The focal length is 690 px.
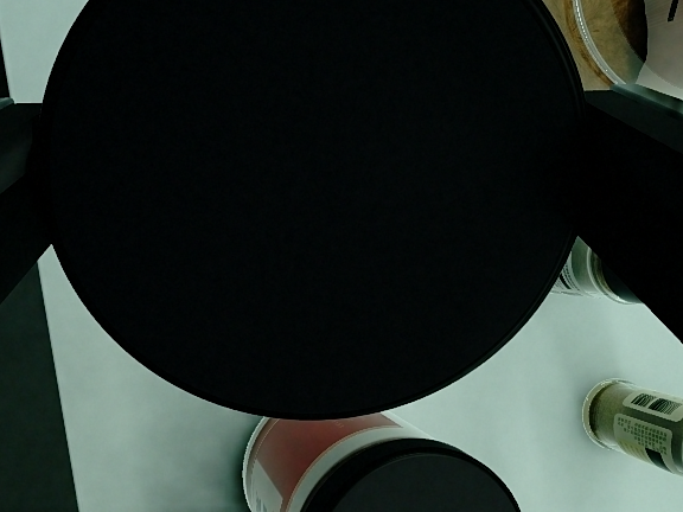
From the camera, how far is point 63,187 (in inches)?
4.07

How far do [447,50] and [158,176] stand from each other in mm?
46

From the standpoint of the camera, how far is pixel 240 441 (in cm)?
34.1

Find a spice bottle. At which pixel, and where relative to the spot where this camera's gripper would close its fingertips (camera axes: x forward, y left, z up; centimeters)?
(614, 427), offset (24.4, -15.0, -11.3)

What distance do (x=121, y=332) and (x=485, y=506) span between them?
0.576 feet

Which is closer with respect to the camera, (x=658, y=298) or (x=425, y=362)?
(x=658, y=298)

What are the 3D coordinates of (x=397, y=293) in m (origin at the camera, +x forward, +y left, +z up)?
(0.114, -0.009, -0.006)

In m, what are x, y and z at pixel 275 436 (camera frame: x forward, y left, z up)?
(0.309, 0.030, -0.081)

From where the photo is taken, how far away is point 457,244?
11.1cm

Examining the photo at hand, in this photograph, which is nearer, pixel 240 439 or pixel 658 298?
pixel 658 298

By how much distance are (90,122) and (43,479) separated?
0.535m

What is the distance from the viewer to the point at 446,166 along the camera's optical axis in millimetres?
106

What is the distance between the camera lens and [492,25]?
98 mm

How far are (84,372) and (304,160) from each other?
0.824 ft

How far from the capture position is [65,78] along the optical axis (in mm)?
97

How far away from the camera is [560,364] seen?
1.304 feet

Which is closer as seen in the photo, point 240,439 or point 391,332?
point 391,332

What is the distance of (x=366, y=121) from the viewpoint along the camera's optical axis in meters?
0.102
